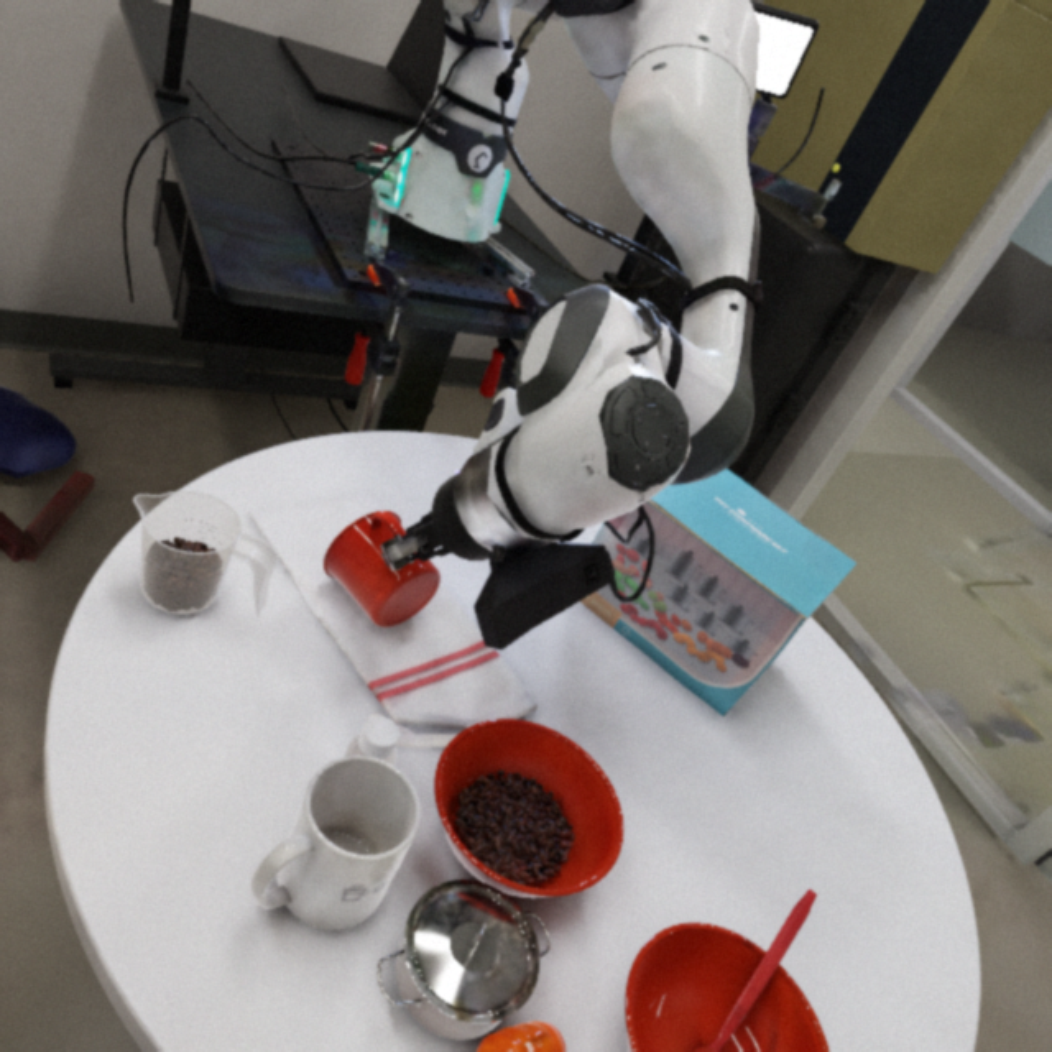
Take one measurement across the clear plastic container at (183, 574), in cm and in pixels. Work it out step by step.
Real span ≈ 11.1 cm
Edge pixels: (141, 551), (275, 556)
Span in pixels = sqrt((275 - 141)^2 + (556 - 551)^2) = 134 px
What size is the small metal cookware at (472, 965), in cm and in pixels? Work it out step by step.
Real span ≈ 9.9 cm
Edge pixels: (472, 879), (472, 1024)
Span in pixels = 1024 - 879 = 145 px
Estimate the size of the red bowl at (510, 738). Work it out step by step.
Real span ≈ 15.8 cm
Edge pixels: (499, 718), (558, 895)
Span in pixels = sqrt((558 - 499)^2 + (895 - 718)^2) = 187 px
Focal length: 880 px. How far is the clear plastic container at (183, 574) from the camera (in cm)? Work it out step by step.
Distance from the camera = focal length * real span / span in pixels = 880 * 11.1 / 134 = 72.9 cm
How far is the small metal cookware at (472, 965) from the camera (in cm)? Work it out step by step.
Distance from the camera = focal length * real span / span in pixels = 880 * 9.9 / 145 = 60.1 cm
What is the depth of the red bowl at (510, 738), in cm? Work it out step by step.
Distance from the camera = focal length * real span / span in pixels = 880 * 15.8 / 187 = 74.4 cm
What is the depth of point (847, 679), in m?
1.10
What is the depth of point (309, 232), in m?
1.18
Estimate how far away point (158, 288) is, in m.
2.23
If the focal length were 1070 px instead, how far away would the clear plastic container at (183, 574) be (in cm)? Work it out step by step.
Distance from the camera = focal length * real span / span in pixels = 1070 * 11.1 / 134 = 88.6 cm
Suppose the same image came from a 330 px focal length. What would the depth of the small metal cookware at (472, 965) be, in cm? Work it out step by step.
Distance from the camera = focal length * real span / span in pixels = 330 * 9.9 / 145 = 22.5 cm
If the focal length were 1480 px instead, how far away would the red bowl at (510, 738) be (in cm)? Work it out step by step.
Distance from the camera = focal length * real span / span in pixels = 1480 * 15.8 / 187 = 125.0 cm
